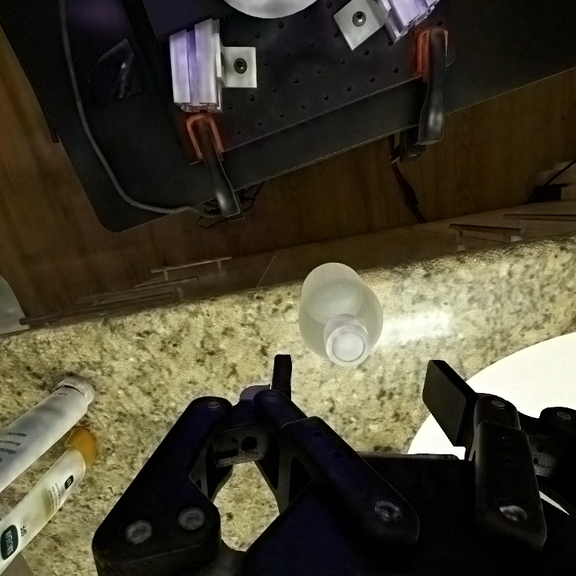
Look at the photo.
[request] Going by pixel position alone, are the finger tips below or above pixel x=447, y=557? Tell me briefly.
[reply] In the picture, the finger tips are above pixel x=447, y=557.
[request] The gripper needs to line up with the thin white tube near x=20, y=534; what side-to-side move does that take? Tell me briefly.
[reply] Probably 276 mm to the left.
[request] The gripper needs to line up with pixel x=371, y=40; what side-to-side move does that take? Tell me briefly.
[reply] Probably 52 mm to the right.
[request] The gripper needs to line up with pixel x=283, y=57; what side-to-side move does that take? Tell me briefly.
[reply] Probably 39 mm to the left.
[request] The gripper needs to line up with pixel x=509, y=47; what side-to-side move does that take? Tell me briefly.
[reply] Probably 202 mm to the right.
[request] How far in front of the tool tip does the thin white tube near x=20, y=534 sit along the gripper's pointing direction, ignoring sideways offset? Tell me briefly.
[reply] Approx. 80 mm.
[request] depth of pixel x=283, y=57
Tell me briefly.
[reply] I'd say 372 mm.
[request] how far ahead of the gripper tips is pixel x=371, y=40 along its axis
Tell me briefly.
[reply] Estimated 297 mm.
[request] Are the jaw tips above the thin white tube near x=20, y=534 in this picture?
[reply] Yes.
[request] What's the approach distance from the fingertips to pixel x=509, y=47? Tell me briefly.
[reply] About 306 mm along the axis.
